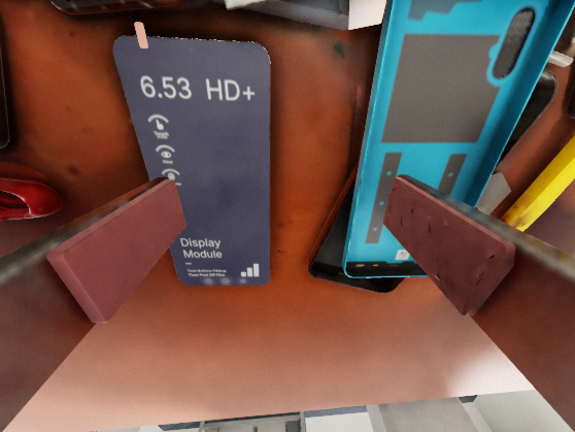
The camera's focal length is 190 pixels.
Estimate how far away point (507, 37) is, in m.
0.091
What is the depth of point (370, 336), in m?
0.215
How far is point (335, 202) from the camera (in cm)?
14.0
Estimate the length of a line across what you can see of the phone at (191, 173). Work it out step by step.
Physical size ≈ 16.2 cm
Endpoints: (191, 39), (191, 285)
Size in pixels = 285 − 39 = 246 px
